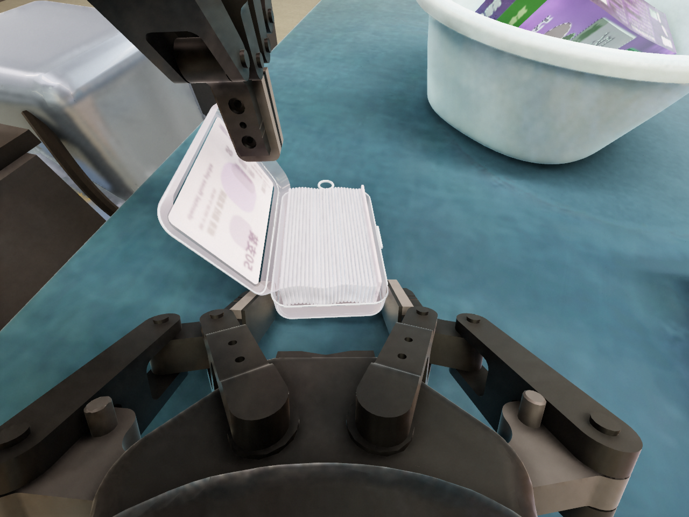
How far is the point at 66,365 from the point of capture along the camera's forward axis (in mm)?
138

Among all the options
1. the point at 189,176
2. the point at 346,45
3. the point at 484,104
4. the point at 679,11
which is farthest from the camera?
the point at 346,45

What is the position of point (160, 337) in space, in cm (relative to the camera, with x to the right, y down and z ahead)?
(-6.2, 2.6, 9.1)

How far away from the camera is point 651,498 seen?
0.12 meters

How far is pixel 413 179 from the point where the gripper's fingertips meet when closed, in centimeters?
13.0

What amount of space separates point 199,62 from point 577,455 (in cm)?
14.5

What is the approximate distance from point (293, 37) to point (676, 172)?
45.2 cm

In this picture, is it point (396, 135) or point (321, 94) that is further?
point (321, 94)

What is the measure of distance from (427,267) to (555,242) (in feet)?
0.32

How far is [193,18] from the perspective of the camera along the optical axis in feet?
0.22

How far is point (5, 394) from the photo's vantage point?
0.427 feet

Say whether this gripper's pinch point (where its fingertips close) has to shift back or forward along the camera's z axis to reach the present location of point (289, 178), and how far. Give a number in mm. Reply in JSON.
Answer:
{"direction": "forward", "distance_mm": 66}

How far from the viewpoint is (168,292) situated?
0.16 metres

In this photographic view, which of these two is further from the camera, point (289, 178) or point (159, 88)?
point (159, 88)

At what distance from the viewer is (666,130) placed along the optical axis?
279 mm

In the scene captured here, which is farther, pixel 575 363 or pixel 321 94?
pixel 321 94

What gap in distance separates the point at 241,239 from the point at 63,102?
321 mm

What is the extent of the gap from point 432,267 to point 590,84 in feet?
0.49

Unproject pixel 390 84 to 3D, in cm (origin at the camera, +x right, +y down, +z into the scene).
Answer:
(5.3, -20.0, 31.2)

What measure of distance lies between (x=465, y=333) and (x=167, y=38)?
0.448 feet

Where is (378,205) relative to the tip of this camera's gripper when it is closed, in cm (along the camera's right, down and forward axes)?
(3.4, -6.1, 5.3)

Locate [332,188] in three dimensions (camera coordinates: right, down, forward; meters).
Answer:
(-0.008, -0.047, 0.184)

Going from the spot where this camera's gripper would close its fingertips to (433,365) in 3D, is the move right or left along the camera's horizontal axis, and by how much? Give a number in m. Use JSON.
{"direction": "right", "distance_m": 0.056}

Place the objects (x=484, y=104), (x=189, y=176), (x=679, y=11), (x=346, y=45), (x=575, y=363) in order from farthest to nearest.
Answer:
(x=346, y=45)
(x=679, y=11)
(x=484, y=104)
(x=575, y=363)
(x=189, y=176)

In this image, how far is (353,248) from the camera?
15.1cm

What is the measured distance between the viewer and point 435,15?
191 millimetres

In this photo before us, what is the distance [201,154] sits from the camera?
12.0cm
